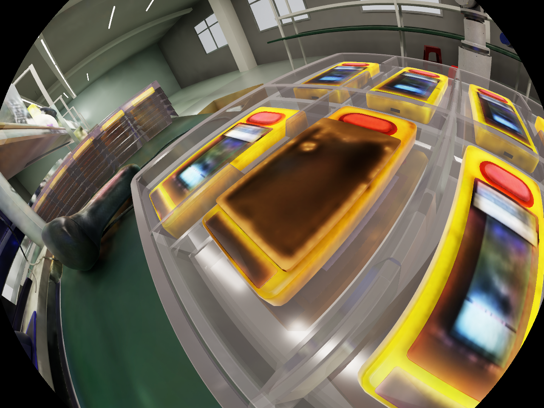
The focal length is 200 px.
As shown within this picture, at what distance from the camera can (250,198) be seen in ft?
0.295

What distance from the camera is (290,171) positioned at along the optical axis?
3.68 inches

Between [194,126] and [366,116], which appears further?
[194,126]

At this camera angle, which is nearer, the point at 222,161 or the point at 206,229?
the point at 206,229

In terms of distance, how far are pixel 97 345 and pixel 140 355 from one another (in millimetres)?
68

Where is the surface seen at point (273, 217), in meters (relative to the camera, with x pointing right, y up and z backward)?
(0.000, -0.005, -0.079)

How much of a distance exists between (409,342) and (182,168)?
0.537 ft

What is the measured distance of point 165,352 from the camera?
83 millimetres

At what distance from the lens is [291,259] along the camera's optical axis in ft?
0.212

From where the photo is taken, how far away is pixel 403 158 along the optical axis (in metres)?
0.092

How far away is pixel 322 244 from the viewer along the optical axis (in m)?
0.067

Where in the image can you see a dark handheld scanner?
(67, 243)

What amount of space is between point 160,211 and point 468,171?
17.5cm

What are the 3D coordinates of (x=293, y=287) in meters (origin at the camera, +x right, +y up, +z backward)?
(0.008, -0.030, -0.065)

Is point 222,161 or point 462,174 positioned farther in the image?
point 222,161

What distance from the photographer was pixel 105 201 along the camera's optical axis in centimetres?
17.1

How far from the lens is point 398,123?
0.097 metres

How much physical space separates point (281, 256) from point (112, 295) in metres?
0.169

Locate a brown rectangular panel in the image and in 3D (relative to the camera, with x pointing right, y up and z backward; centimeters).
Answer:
(331, 158), at (2.9, 2.2, -9.1)
